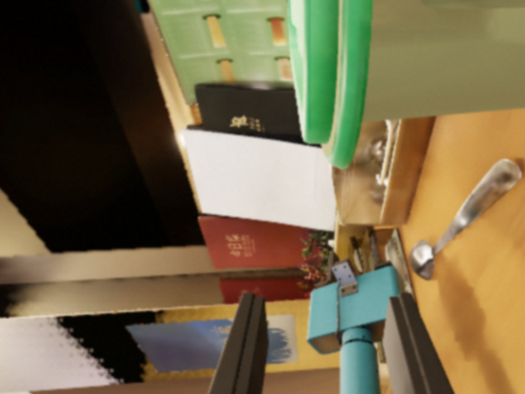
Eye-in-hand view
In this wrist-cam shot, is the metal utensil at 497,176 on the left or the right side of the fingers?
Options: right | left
right
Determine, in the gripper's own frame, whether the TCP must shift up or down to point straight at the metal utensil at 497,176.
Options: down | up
down
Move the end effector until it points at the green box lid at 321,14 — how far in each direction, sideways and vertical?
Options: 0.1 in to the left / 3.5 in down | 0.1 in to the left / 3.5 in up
0.1 in to the left / 3.5 in up
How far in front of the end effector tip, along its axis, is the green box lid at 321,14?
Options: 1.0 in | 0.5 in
0.5 in
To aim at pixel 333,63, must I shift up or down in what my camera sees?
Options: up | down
up
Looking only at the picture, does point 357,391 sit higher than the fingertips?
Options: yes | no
no
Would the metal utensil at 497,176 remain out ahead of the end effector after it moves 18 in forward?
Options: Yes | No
No
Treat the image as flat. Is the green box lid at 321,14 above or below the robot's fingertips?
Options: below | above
above
